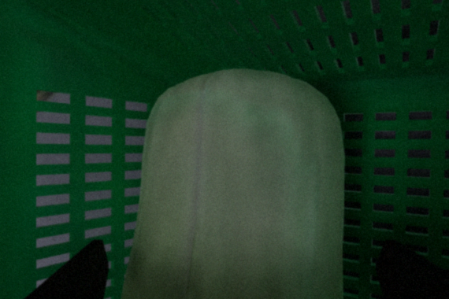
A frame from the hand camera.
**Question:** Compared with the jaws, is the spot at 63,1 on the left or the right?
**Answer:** Left.

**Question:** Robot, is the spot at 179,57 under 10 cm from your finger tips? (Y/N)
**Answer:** Y.

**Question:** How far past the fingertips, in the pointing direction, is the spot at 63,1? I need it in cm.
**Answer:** Around 3.8 cm.

